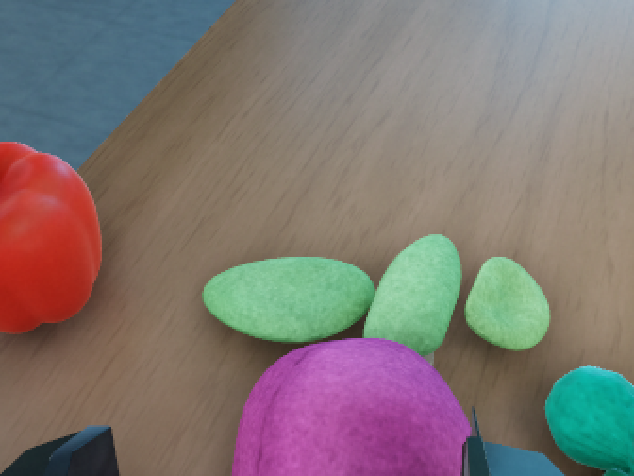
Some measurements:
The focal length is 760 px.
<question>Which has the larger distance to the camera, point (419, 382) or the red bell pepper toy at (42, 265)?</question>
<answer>the red bell pepper toy at (42, 265)</answer>
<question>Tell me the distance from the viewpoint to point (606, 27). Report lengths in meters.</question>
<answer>0.31 m</answer>
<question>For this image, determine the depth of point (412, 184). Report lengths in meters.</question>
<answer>0.26 m</answer>
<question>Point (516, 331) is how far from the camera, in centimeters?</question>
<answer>20 cm</answer>
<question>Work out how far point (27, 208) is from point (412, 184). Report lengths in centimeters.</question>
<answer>13 cm</answer>
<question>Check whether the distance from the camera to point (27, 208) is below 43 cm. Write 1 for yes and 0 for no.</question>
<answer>1</answer>
